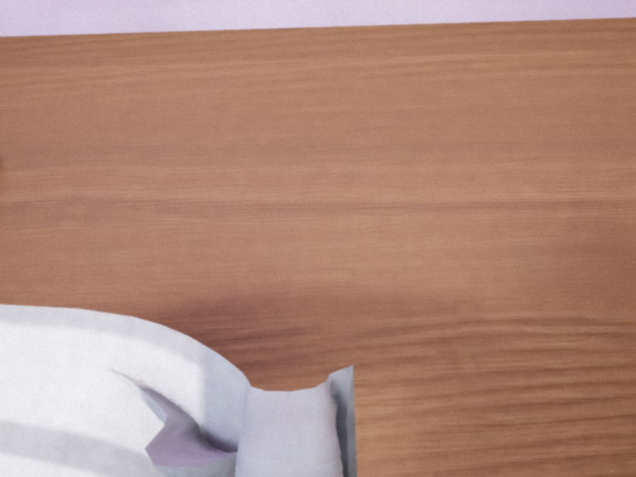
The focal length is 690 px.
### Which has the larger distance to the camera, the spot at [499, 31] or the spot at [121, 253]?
the spot at [499, 31]

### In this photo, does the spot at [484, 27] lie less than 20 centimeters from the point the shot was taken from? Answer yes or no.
no

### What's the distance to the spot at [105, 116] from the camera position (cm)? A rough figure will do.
about 49 centimeters

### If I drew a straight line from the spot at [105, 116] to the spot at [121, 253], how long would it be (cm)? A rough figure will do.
about 12 centimeters

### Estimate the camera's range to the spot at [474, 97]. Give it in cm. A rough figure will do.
about 50 centimeters

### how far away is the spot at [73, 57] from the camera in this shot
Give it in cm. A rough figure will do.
about 52 centimeters

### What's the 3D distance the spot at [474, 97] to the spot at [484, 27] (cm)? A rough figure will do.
about 8 centimeters

